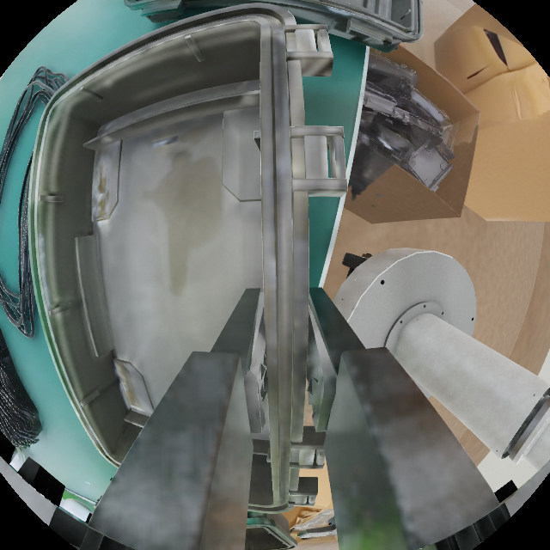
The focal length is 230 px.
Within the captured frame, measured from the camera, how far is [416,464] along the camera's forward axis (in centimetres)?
1.2

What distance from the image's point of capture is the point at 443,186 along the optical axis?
478mm

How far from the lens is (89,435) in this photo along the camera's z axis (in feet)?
0.223

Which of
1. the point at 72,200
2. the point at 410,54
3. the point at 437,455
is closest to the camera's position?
the point at 437,455

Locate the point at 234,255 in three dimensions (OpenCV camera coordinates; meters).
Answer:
(-0.013, -0.006, 0.075)

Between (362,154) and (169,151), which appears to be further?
(362,154)

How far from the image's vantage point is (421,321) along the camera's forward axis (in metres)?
0.521

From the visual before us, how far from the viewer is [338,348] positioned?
0.128 ft

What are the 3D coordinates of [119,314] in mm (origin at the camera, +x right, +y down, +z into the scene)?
(-68, 17, 86)

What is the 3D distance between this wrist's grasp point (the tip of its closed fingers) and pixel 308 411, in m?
0.561

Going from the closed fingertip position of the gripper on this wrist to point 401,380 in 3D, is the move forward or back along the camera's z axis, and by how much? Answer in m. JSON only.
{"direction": "back", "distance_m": 0.048}

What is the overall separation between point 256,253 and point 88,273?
0.242 feet

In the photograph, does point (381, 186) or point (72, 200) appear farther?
point (381, 186)

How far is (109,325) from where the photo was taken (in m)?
0.088

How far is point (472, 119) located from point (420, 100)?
6.89 inches

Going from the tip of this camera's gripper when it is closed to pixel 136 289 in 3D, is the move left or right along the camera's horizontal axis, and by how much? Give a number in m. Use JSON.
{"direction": "left", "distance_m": 0.059}

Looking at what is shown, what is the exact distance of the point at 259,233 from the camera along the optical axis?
7.2 centimetres

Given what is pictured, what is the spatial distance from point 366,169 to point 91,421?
0.574 meters

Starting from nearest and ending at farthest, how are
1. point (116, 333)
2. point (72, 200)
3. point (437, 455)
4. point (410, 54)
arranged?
point (437, 455)
point (72, 200)
point (116, 333)
point (410, 54)

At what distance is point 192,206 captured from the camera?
7.3 centimetres

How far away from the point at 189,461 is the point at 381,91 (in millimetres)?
666

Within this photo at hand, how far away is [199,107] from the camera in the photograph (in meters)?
0.061

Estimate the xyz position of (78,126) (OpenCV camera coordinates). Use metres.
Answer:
(-0.083, -0.063, 0.059)

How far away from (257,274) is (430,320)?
1.994 ft

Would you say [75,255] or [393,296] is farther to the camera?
[393,296]

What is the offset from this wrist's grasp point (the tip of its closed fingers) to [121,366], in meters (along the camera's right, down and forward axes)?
(-0.078, 0.033, 0.019)

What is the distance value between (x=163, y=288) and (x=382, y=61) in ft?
2.383
